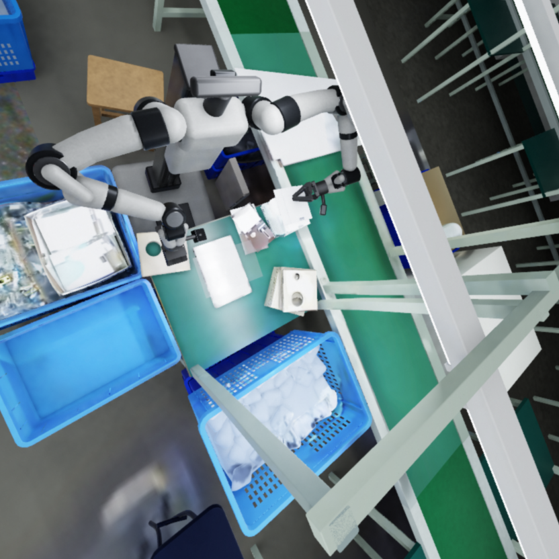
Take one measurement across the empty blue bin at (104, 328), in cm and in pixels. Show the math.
True span: about 33.1 cm
Edge pixels: (58, 311), (102, 405)
Span in pixels = sqrt((102 - 58)^2 + (405 - 311)^2) = 104 px
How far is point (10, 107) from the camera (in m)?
1.661
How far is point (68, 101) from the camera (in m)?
1.793
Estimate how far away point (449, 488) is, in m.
1.604
